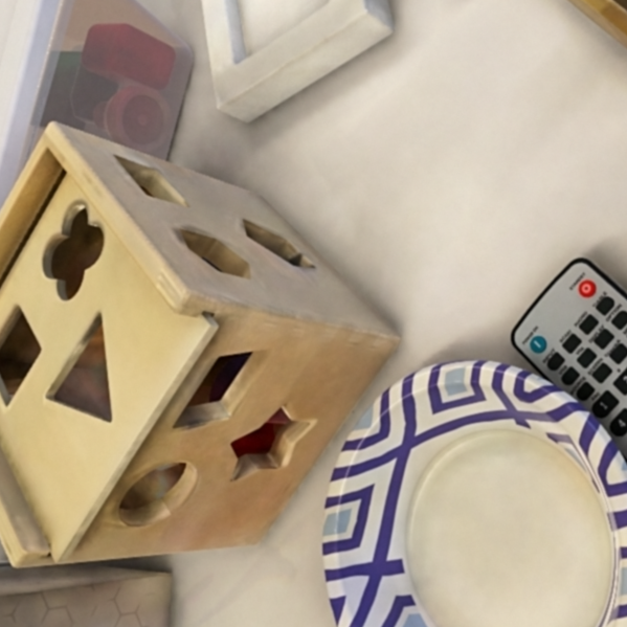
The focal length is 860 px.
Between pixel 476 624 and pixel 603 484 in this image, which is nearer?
pixel 603 484

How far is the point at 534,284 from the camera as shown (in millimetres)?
386

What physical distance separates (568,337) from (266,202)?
21.4cm

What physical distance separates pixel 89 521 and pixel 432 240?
0.202 metres

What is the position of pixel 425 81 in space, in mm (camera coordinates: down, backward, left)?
(-122, -442, -59)

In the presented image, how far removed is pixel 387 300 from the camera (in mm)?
438

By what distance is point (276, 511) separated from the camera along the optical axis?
1.505ft

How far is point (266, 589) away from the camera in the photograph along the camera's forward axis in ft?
1.518

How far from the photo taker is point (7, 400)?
1.359 ft

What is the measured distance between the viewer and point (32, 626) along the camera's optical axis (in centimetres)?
44.0

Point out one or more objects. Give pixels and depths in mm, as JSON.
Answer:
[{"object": "wooden shape sorter cube", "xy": [104, 304], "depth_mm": 374}]

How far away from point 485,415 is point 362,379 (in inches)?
2.83

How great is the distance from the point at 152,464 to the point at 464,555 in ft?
0.466

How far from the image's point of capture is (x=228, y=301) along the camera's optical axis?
338 mm

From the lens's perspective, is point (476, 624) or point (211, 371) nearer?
point (476, 624)

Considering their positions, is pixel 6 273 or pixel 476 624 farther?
pixel 6 273

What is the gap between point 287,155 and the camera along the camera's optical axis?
0.499m

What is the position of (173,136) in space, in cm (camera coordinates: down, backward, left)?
(-11.7, -56.9, 9.2)
